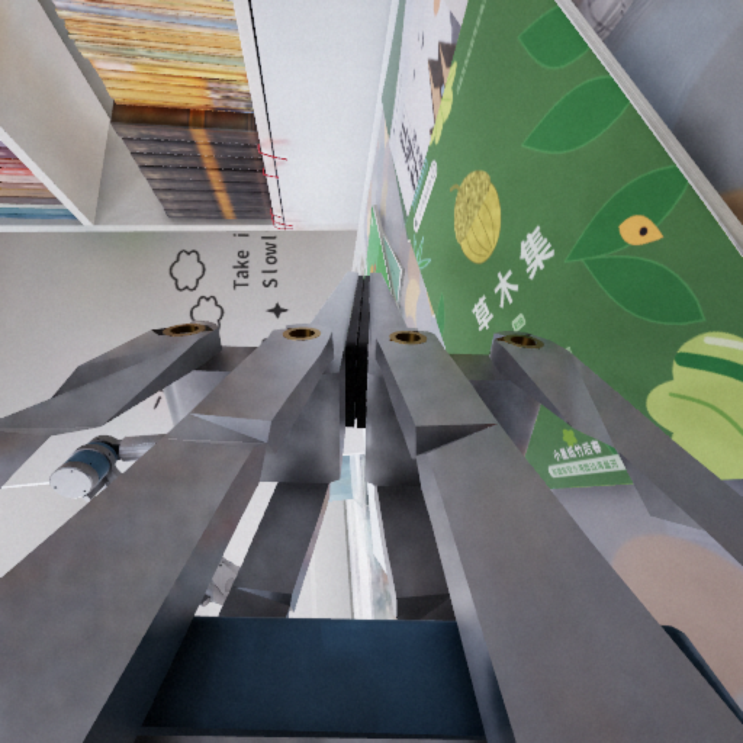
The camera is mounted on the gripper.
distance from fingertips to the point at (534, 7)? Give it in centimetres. around 12.4 cm
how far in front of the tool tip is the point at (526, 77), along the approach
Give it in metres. around 0.040 m
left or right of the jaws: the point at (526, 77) right
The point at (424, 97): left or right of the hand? right
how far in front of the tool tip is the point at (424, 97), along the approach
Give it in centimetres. around 18.4 cm
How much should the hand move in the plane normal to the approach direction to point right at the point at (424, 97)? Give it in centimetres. 4.3 cm to the right / 10.7 cm up
